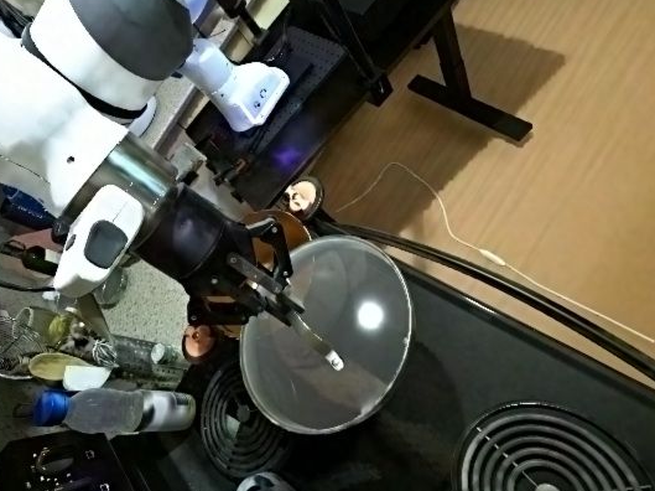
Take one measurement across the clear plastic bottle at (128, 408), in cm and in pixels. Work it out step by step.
Physical size ≈ 7.5 cm
Opposite edges: (128, 389), (128, 432)
Size in the image = 432 - 389 = 43 px
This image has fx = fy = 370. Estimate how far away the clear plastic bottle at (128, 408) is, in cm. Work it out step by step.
Depth = focal length * physical size / size in the image = 370 * 7.5 / 43 = 64.5 cm
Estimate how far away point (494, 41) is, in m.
1.762
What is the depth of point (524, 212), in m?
1.437
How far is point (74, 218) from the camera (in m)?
0.268
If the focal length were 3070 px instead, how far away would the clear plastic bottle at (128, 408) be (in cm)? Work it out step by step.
Depth = focal length * physical size / size in the image = 3070 * 7.5 / 43 = 535.5 cm
